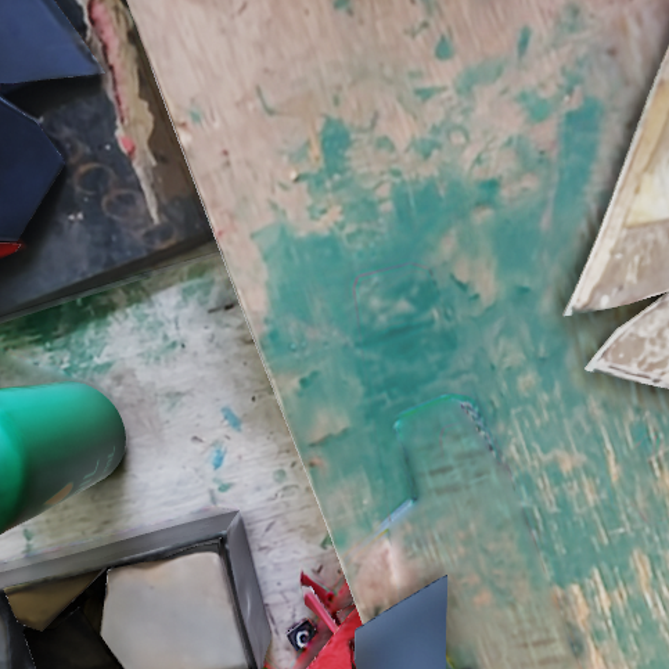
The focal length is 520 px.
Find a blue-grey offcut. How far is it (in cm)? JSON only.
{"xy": [417, 648], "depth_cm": 20.8}
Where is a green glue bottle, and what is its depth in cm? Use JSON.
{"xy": [25, 463], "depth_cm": 18.0}
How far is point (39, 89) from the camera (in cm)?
22.6
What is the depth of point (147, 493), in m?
0.261
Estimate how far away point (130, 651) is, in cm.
23.8
